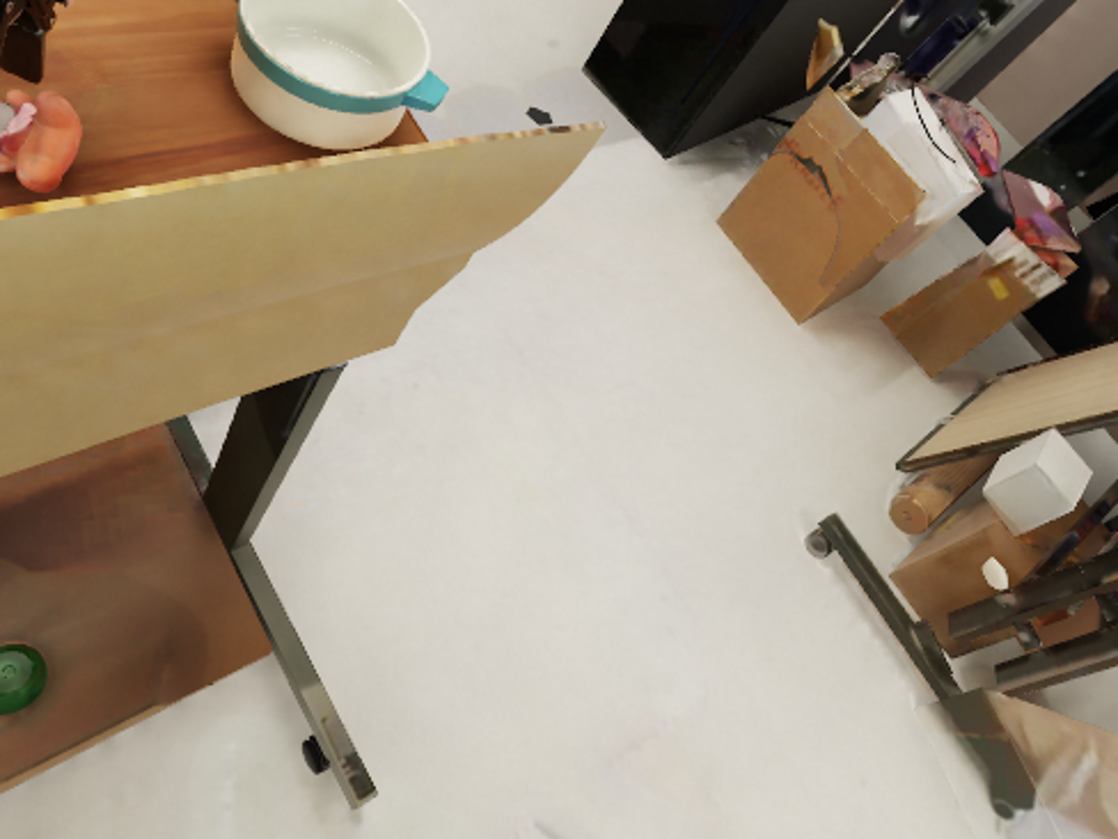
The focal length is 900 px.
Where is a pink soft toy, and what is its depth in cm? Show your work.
Pixel: (53, 124)
Opposite edges: (24, 185), (30, 96)
Apparent size = √((30 - 24)² + (185 - 96)²) = 89 px
Physical size ≈ 5.0 cm
Depth = focal length · physical size / apparent size = 900 · 5.0 / 89 = 50.6 cm
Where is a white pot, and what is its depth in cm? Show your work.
Pixel: (337, 72)
Opposite edges: (231, 61), (425, 33)
Apparent size = √((425 - 231)² + (61 - 33)²) = 196 px
Physical size ≈ 13.0 cm
Depth = focal length · physical size / apparent size = 900 · 13.0 / 196 = 59.7 cm
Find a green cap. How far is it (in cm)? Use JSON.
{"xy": [14, 688], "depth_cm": 90.5}
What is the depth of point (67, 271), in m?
0.355
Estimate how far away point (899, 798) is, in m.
1.422
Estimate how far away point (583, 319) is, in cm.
168.0
